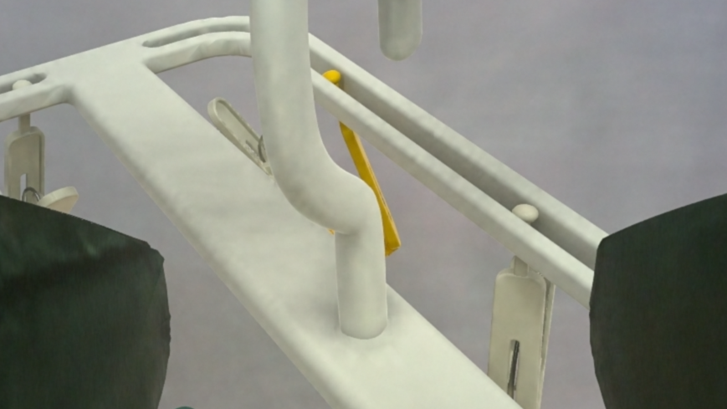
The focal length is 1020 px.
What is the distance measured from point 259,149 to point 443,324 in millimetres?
296

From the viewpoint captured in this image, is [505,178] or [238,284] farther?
[505,178]

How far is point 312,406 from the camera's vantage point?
2.060 feet

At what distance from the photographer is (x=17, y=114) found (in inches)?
11.85

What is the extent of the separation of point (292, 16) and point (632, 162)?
48.3cm

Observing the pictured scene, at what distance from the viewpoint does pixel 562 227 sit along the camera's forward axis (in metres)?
0.235

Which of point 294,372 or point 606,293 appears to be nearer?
point 606,293

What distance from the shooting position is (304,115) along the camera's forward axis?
15.6 centimetres

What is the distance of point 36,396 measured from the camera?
6.9cm

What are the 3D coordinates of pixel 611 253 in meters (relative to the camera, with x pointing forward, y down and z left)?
(0.103, 0.005, -0.025)

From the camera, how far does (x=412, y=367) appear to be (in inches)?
7.75

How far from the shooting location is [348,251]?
191mm

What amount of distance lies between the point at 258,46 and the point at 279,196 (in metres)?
0.103

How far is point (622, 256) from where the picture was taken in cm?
10.0

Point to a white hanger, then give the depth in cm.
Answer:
[381, 385], 19.3 cm

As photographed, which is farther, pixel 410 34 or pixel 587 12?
pixel 587 12

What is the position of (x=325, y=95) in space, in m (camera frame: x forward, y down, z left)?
(0.292, -0.031, 0.011)

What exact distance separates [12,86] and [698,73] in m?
0.403
